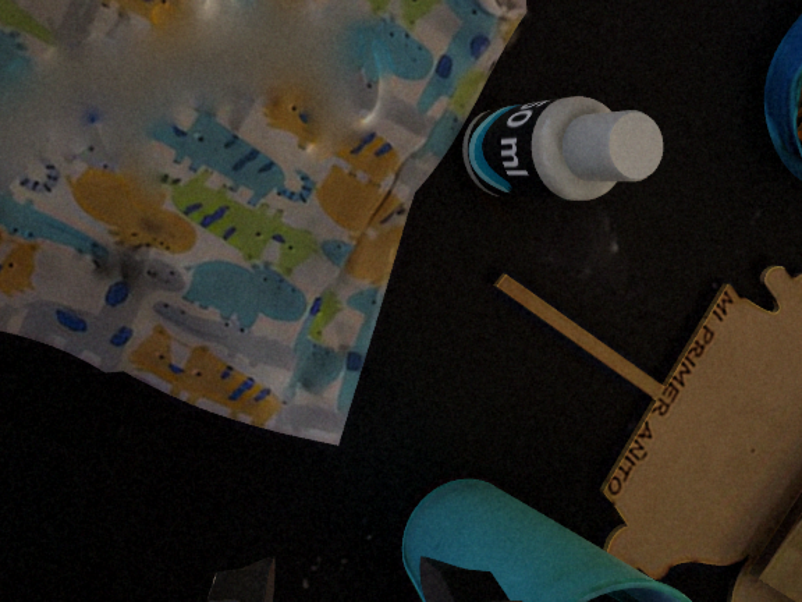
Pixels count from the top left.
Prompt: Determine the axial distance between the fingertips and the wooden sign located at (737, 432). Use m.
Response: roughly 0.154 metres

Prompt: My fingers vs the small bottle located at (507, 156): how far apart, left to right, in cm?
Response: 6.0 centimetres to the right

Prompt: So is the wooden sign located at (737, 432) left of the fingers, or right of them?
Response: right

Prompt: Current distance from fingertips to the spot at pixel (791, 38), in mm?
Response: roughly 299 millimetres

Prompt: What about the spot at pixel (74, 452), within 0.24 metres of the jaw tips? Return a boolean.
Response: true

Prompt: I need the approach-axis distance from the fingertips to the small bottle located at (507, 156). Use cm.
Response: roughly 6.3 centimetres

